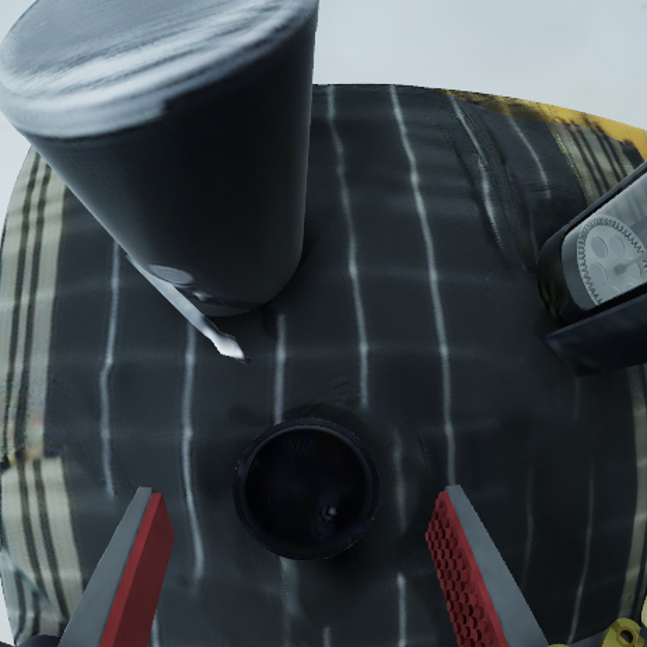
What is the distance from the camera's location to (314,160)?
212 millimetres

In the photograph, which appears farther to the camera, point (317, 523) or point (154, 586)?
point (317, 523)

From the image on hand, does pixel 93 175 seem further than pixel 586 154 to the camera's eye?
No

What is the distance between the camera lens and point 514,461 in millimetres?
178

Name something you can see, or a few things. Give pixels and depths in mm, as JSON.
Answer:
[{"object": "cylindrical container", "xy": [195, 81], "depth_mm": 56}, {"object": "glass carafe", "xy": [628, 247], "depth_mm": 133}, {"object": "black round cap", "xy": [301, 502], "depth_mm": 164}]

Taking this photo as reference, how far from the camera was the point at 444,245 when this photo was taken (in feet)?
0.67

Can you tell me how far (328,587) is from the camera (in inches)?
6.06

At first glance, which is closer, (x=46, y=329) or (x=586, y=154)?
(x=46, y=329)

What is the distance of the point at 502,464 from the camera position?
177 mm

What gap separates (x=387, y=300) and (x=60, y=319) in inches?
6.61

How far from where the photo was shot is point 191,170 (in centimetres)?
7.6

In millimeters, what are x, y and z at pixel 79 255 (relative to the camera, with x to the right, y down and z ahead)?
(-131, -39, 188)

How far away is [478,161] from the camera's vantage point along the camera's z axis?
0.713 ft

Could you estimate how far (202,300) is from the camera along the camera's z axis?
156 mm

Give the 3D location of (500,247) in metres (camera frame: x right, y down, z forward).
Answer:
(0.099, -0.043, 0.208)

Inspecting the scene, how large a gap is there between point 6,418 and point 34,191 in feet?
0.45

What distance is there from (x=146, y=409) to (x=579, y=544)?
0.783 ft

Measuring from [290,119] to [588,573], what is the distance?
10.13 inches
